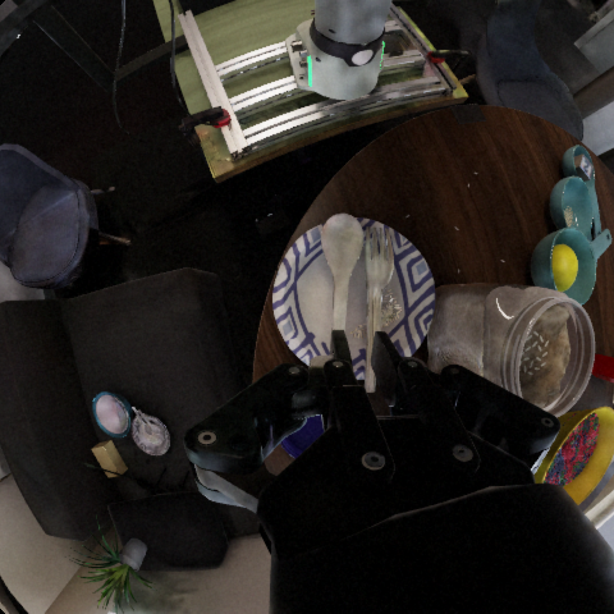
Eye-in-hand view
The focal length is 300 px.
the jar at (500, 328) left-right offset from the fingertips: right 10.1 centimetres
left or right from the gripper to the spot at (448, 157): right
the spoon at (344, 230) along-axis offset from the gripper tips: 11.4 centimetres
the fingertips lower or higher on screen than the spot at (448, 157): lower
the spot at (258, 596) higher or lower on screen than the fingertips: lower
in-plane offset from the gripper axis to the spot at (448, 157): right 13.4 centimetres, up 14.0 centimetres
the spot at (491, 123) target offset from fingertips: right 21.0 centimetres, up 20.3 centimetres, forward 19.8 centimetres
